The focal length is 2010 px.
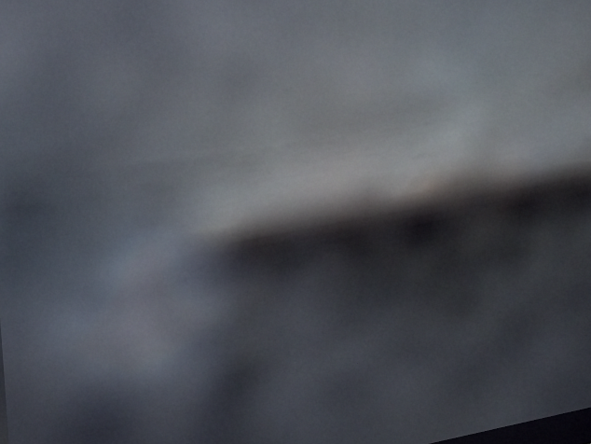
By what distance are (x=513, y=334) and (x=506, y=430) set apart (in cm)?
29.2

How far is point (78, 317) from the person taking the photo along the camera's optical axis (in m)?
4.286

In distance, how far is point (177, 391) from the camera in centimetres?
450.3

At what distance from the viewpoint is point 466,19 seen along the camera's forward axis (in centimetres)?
419.7

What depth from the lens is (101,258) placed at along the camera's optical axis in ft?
13.839

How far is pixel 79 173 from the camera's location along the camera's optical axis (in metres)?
4.076

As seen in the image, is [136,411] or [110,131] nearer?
[110,131]

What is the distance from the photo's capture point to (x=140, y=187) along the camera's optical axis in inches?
163.33

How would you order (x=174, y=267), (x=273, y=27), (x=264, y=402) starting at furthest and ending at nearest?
1. (x=264, y=402)
2. (x=174, y=267)
3. (x=273, y=27)

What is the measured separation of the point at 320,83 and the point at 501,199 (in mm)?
595

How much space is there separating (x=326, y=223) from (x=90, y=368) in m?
0.605

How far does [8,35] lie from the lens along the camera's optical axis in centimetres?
384.0

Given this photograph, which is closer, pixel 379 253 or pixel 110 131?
pixel 110 131

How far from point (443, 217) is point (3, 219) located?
1012 mm

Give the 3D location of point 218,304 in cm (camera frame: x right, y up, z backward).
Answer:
(-16.9, -18.1, -440.1)

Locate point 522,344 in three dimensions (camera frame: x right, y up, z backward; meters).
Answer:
(0.544, -0.294, -4.803)

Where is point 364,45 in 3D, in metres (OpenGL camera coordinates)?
(0.143, 0.365, -4.144)

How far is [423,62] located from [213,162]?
0.492 meters

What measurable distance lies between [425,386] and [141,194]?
983 mm

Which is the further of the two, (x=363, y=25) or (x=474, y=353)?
(x=474, y=353)

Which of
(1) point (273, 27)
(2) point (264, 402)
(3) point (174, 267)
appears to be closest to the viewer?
(1) point (273, 27)

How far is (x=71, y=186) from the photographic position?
408.7 centimetres

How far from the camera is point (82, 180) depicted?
13.415 ft
